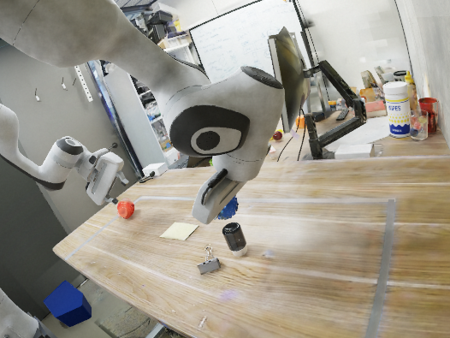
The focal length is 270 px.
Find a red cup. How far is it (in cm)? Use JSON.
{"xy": [428, 107], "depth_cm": 74.6}
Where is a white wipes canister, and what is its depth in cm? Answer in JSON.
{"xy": [396, 103], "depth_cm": 81.8}
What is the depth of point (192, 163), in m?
1.421
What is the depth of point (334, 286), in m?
0.439
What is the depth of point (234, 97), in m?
0.336
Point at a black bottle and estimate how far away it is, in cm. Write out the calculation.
Position in the image: (233, 239)
Endpoints: (228, 223), (240, 250)
Size in the image = √((240 - 228)² + (250 - 223)²) = 30 px
Real size ≈ 7.1 cm
Depth = focal length × real size / size in the image = 270 × 7.1 / 30 = 63.9 cm
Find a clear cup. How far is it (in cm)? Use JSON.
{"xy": [421, 119], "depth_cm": 74.7}
